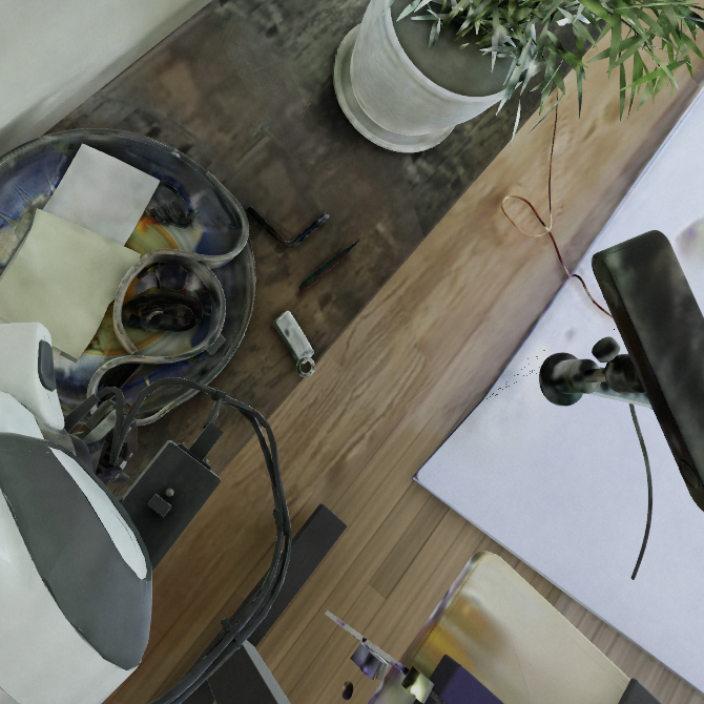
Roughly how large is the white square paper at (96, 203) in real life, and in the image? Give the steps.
Physical size ≈ 7.4 cm
Endpoints: (85, 227), (119, 159)
Apparent size = √((119 - 85)² + (227 - 159)²) = 76 px
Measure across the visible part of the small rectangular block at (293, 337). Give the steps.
Physical size ≈ 7.0 cm
Endpoints: (281, 314), (312, 374)
Apparent size = √((312 - 281)² + (374 - 314)²) = 68 px
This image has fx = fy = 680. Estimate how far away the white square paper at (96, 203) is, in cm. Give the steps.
Depth = focal length · physical size / apparent size = 680 · 7.4 / 76 = 66.2 cm
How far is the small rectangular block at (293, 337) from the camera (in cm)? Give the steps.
Depth = focal length · physical size / apparent size = 680 · 7.0 / 68 = 70.0 cm
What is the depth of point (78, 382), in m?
0.632
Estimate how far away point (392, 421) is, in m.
1.565
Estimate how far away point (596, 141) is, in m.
1.908
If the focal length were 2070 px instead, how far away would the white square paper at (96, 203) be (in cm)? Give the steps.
Depth = focal length · physical size / apparent size = 2070 · 7.4 / 76 = 201.6 cm
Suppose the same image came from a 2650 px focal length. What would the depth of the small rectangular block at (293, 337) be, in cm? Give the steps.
Depth = focal length · physical size / apparent size = 2650 · 7.0 / 68 = 272.8 cm
